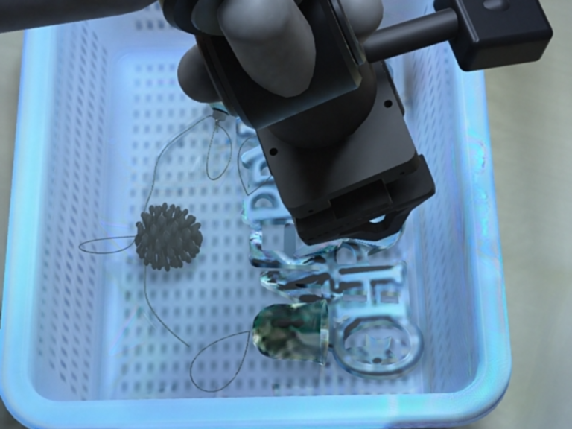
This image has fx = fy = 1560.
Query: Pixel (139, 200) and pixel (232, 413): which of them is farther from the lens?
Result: pixel (139, 200)
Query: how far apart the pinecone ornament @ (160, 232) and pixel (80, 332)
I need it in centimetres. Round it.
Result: 8cm
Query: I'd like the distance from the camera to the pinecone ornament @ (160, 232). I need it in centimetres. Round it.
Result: 92cm
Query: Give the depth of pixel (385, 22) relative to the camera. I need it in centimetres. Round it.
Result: 101cm
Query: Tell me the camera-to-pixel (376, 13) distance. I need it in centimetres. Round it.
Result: 61cm
